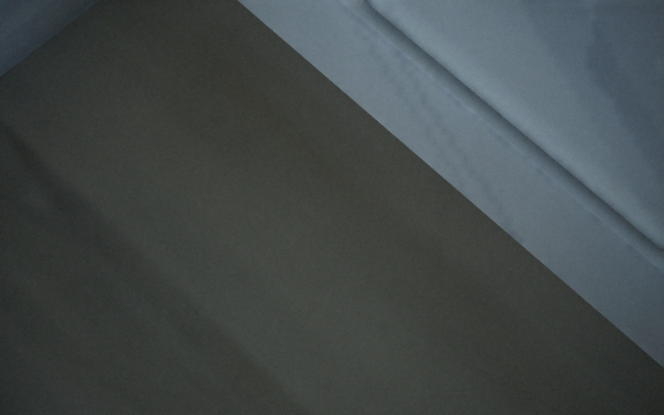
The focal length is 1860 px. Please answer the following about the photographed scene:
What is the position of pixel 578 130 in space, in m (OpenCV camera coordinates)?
(0.077, -0.024, 0.581)

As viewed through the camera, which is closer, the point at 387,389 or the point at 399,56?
the point at 399,56

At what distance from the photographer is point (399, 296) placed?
0.767 metres

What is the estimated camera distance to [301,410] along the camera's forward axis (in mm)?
744

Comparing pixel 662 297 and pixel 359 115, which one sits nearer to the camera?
pixel 662 297

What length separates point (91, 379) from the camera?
747 mm

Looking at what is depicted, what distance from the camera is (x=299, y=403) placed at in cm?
74.5

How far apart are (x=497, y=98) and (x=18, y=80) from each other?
0.914 ft

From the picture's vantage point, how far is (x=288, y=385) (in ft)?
2.455

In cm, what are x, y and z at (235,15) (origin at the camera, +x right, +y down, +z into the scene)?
(-4.3, -8.5, 82.7)

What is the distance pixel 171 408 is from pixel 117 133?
129mm

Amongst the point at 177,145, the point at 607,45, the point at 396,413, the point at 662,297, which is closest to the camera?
the point at 607,45

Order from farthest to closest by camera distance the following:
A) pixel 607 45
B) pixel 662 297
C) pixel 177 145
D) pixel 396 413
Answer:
1. pixel 177 145
2. pixel 396 413
3. pixel 662 297
4. pixel 607 45

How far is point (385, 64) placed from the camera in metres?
0.639

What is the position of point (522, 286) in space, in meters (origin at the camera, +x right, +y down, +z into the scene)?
(0.079, 0.033, 0.771)

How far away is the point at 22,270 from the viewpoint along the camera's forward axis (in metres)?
0.768

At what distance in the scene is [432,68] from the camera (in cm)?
62.1

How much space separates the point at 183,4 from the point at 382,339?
183mm

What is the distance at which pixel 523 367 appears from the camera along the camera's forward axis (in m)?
0.755

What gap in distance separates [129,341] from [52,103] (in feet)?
0.387

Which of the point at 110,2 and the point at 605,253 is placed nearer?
the point at 605,253

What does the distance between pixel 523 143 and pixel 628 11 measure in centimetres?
10.2

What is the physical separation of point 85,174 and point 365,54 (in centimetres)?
18.9
